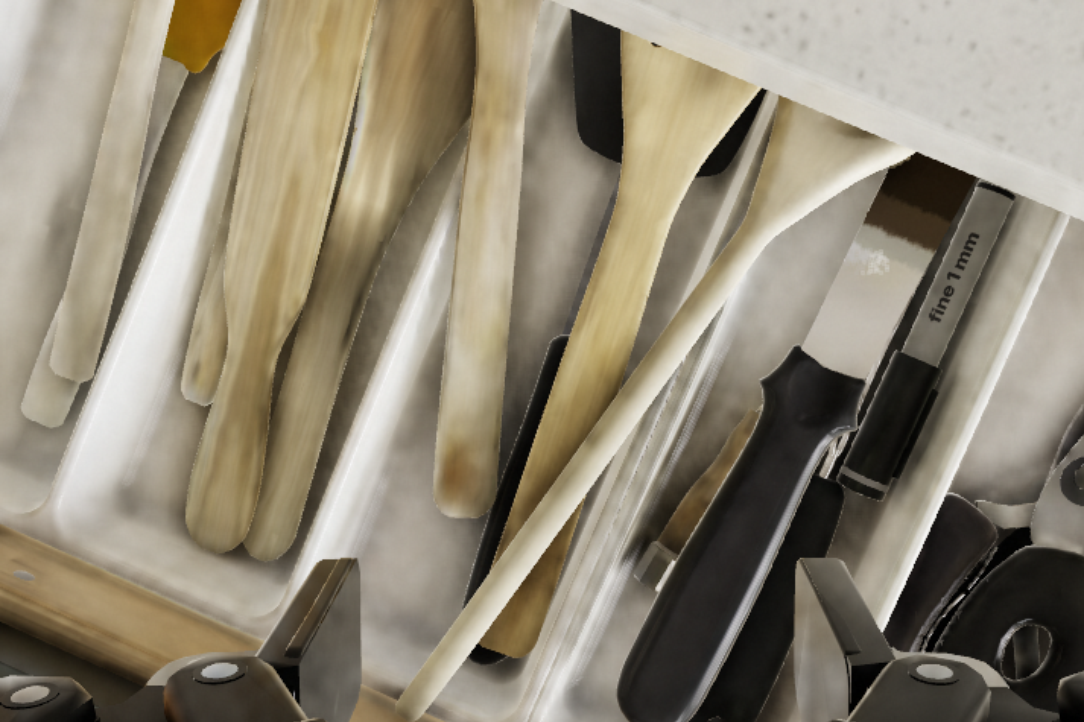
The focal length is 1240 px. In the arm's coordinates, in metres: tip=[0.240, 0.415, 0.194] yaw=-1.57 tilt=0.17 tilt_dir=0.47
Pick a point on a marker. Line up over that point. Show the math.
Marker: pixel (954, 297)
Where the gripper would land: (634, 438)
Error right in the picture ≈ 0.111 m
Error up in the picture ≈ 0.049 m
Picture right, in the arm's axes = (cos(yaw), sin(yaw)) = (cos(-1.57), sin(-1.57)) = (0.001, -1.000)
Picture up, in the arm's axes = (-sin(yaw), cos(yaw)) = (1.000, 0.001)
Move = error right * picture right + error up * picture up = 0.111 * (0.001, -1.000) + 0.049 * (1.000, 0.001) = (0.049, -0.111) m
Target = tip + move = (0.240, 0.415) + (0.049, -0.111) = (0.289, 0.304) m
Length of the move = sqrt(0.049^2 + (-0.111)^2) = 0.121 m
Lined up already (within 0.02 m)? 0.121 >= 0.02, so no
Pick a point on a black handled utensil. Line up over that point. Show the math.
Black handled utensil: pixel (833, 347)
Where the gripper would land: (634, 438)
Error right in the picture ≈ 0.065 m
Error up in the picture ≈ 0.032 m
Picture right, in the arm's axes = (cos(yaw), sin(yaw)) = (cos(-1.57), sin(-1.57)) = (0.001, -1.000)
Picture up, in the arm's axes = (-sin(yaw), cos(yaw)) = (1.000, 0.001)
Move = error right * picture right + error up * picture up = 0.065 * (0.001, -1.000) + 0.032 * (1.000, 0.001) = (0.032, -0.065) m
Target = tip + move = (0.240, 0.415) + (0.032, -0.065) = (0.272, 0.350) m
Length of the move = sqrt(0.032^2 + (-0.065)^2) = 0.072 m
Lined up already (within 0.02 m)? 0.072 >= 0.02, so no
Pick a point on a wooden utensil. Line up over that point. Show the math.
Wooden utensil: pixel (277, 225)
Where the gripper would land: (634, 438)
Error right in the picture ≈ -0.128 m
Error up in the picture ≈ 0.073 m
Picture right, in the arm's axes = (cos(yaw), sin(yaw)) = (cos(-1.57), sin(-1.57)) = (0.001, -1.000)
Picture up, in the arm's axes = (-sin(yaw), cos(yaw)) = (1.000, 0.001)
Move = error right * picture right + error up * picture up = -0.128 * (0.001, -1.000) + 0.073 * (1.000, 0.001) = (0.073, 0.128) m
Target = tip + move = (0.240, 0.415) + (0.073, 0.128) = (0.313, 0.543) m
Length of the move = sqrt(0.073^2 + 0.128^2) = 0.147 m
Lined up already (within 0.02 m)? 0.147 >= 0.02, so no
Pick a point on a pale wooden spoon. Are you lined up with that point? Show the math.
Pale wooden spoon: pixel (795, 172)
Where the gripper would land: (634, 438)
Error right in the picture ≈ 0.052 m
Error up in the picture ≈ 0.089 m
Picture right, in the arm's axes = (cos(yaw), sin(yaw)) = (cos(-1.57), sin(-1.57)) = (0.001, -1.000)
Picture up, in the arm's axes = (-sin(yaw), cos(yaw)) = (1.000, 0.001)
Move = error right * picture right + error up * picture up = 0.052 * (0.001, -1.000) + 0.089 * (1.000, 0.001) = (0.089, -0.052) m
Target = tip + move = (0.240, 0.415) + (0.089, -0.052) = (0.329, 0.363) m
Length of the move = sqrt(0.089^2 + (-0.052)^2) = 0.103 m
Lined up (within 0.02 m)? 0.103 >= 0.02, so no
